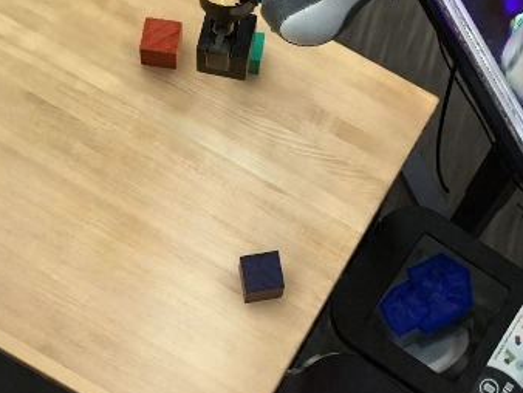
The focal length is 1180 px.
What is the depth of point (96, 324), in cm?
148.7
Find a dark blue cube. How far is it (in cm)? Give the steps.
Position in the image: (270, 283)
Edges: (257, 253), (265, 300)
Size in the image = sqrt((265 - 257)^2 + (300 - 253)^2) = 48 px
Physical size: about 6.3 cm
Depth = focal length * physical size / size in the image = 1180 * 6.3 / 48 = 154.9 cm
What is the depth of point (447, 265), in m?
2.151
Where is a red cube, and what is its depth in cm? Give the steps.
Position in the image: (164, 42)
Edges: (157, 66), (164, 20)
Size in the image = sqrt((164 - 157)^2 + (66 - 20)^2) = 47 px
Physical size: about 6.5 cm
Depth = focal length * physical size / size in the image = 1180 * 6.5 / 47 = 163.2 cm
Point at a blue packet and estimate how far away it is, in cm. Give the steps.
Position in the image: (420, 300)
Edges: (383, 317), (470, 274)
Size in the image = sqrt((470 - 383)^2 + (317 - 274)^2) = 97 px
Physical size: about 18.3 cm
Depth = focal length * physical size / size in the image = 1180 * 18.3 / 97 = 222.6 cm
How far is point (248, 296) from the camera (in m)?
1.496
